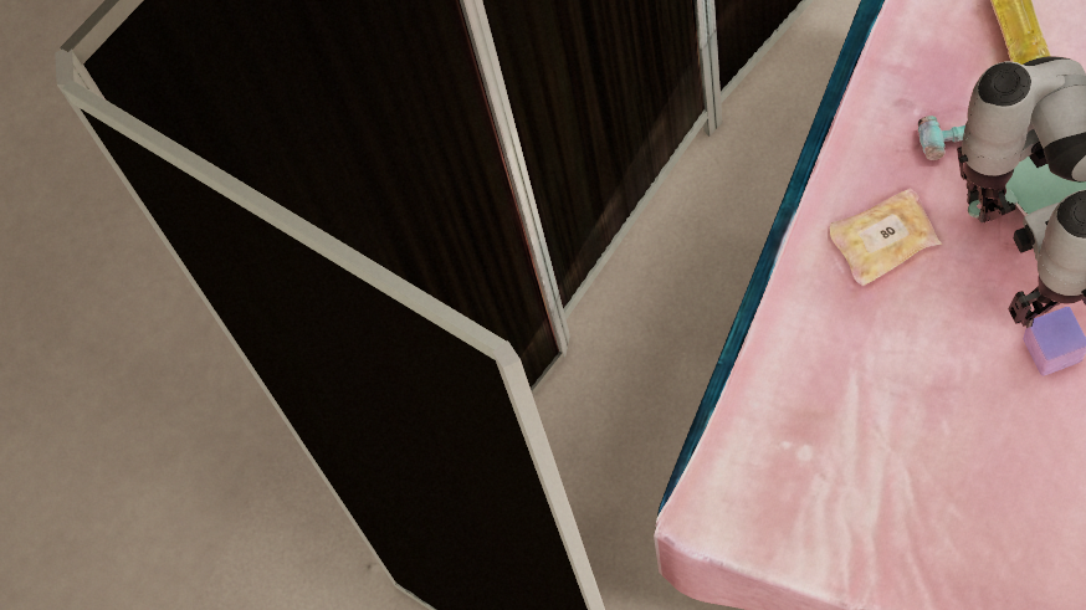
### Planning a pinch grasp on the yellow food bag at (880,234): how wide is it?
about 0.14 m

### Which of the bottle at (1018,14) or the folding screen at (346,18) is the shorter distance from the camera?
the folding screen

